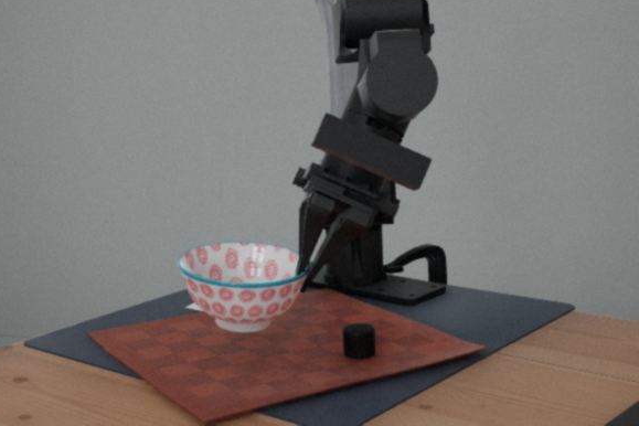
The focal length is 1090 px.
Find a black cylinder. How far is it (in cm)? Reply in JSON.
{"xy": [357, 333], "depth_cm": 95.9}
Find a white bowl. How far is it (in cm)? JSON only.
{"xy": [234, 272], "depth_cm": 102.8}
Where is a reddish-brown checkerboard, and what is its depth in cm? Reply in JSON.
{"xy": [301, 339], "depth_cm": 102.8}
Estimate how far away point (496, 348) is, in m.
0.99
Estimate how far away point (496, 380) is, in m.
0.91
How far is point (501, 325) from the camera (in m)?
1.05
